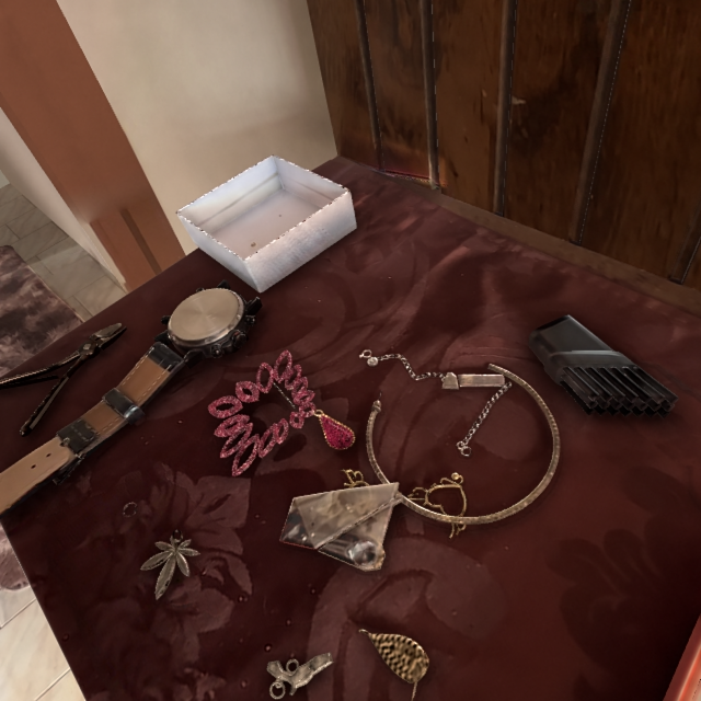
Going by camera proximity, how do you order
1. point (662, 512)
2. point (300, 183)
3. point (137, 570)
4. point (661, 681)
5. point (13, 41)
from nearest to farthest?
point (661, 681)
point (662, 512)
point (137, 570)
point (300, 183)
point (13, 41)

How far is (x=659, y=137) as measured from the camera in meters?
0.238

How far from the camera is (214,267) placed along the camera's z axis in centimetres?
35.4

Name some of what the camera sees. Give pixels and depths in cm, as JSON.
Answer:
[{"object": "watch", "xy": [230, 314], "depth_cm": 29.7}, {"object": "white box", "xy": [296, 203], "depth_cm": 38.4}, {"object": "small clear plastic bag", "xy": [337, 521], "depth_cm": 21.5}, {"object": "pink jewelry", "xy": [337, 437], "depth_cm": 23.9}, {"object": "curved jewelry", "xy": [544, 409], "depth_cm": 23.6}, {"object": "gold leaf earring", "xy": [405, 663], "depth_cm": 18.1}]

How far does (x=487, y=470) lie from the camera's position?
22.6 centimetres

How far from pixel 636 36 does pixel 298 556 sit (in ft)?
0.865

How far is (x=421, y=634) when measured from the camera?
189 millimetres

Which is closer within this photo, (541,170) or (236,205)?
(541,170)

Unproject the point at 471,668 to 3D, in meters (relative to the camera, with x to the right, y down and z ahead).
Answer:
(0.042, 0.111, 0.179)

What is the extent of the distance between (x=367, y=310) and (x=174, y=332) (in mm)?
112

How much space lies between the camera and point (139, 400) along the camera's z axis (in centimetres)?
27.8

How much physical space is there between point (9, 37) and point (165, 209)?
0.925 m

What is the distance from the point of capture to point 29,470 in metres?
0.254

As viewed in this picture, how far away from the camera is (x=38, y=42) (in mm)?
1432

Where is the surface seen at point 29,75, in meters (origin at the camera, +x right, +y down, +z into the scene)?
(-0.926, -0.794, 1.479)

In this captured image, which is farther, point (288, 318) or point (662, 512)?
point (288, 318)

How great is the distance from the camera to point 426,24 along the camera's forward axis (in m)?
0.292

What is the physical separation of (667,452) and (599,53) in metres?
0.181
